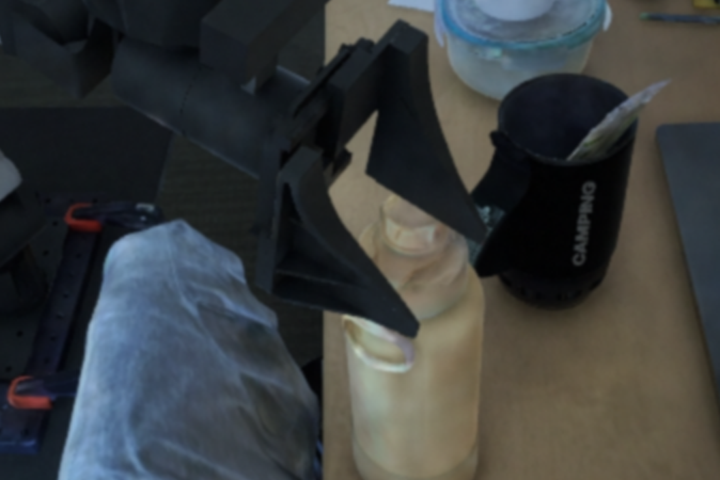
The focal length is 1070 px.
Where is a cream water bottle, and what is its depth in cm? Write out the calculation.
Location: (425, 439)
Endpoints: (350, 382), (479, 388)
Span in the image = sqrt((479 - 350)**2 + (388 - 382)**2) = 129 px
Real span ~ 8.7 cm
Distance from the camera = focal length * real span / span in the image = 1070 * 8.7 / 129 = 72.2 cm
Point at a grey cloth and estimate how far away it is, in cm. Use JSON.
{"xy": [168, 416], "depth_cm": 69.8}
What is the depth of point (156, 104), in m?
0.560
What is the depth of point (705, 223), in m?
0.921
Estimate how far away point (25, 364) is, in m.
0.953
